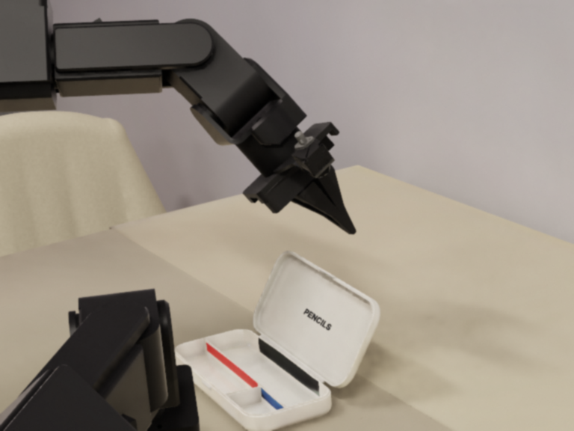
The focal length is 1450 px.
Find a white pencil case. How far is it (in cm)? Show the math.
Pixel: (337, 334)
Endpoints: (222, 408), (349, 285)
Size in the image = √((349 − 222)² + (408 − 285)²) = 177 px
Actual size ≈ 17.0 cm
Distance = focal length × actual size ÷ size in the image = 1450 × 17.0 ÷ 177 = 139.3 cm
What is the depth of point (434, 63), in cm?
199.0
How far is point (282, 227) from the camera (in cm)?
185.7
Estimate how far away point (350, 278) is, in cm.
166.0
